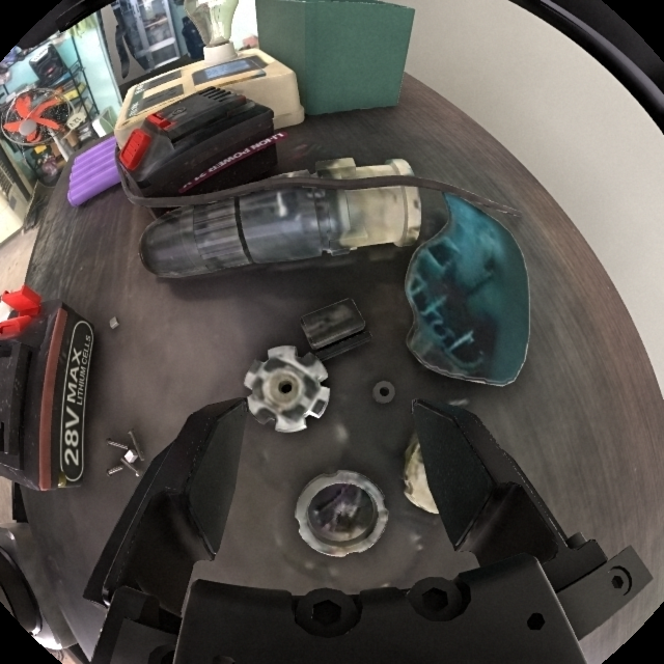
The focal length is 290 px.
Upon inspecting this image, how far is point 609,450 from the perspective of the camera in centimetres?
13.0

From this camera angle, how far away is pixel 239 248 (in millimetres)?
139

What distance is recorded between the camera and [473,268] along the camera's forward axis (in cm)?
13.6

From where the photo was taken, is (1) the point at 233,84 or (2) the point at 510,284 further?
(1) the point at 233,84

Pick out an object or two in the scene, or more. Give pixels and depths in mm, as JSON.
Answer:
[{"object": "dark cable", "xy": [411, 182], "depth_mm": 120}, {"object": "grey cream cylinder", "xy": [249, 232], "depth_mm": 133}, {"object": "red latch button", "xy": [26, 306], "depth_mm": 106}, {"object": "teal plastic housing", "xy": [452, 324], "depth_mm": 140}, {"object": "grey notched disc", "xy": [265, 399], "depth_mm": 133}, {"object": "grey ring", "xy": [352, 525], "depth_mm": 118}]

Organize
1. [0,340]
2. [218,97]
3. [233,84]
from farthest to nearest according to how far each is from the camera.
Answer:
1. [233,84]
2. [218,97]
3. [0,340]

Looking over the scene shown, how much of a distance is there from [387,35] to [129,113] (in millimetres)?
252

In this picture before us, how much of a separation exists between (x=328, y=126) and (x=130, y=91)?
24.5 cm

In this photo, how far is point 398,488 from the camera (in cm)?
12.7

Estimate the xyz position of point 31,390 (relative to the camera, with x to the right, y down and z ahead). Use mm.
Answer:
(-154, 30, 92)

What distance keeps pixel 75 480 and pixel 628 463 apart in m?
0.367

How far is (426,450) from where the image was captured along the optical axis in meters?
0.084

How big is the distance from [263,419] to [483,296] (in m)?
0.123

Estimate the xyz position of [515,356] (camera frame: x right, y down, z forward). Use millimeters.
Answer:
(91, 12, 126)

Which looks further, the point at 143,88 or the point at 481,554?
the point at 143,88

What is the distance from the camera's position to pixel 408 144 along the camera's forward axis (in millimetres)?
230

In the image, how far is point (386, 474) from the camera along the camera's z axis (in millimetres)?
129

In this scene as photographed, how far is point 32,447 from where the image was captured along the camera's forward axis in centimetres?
8.3
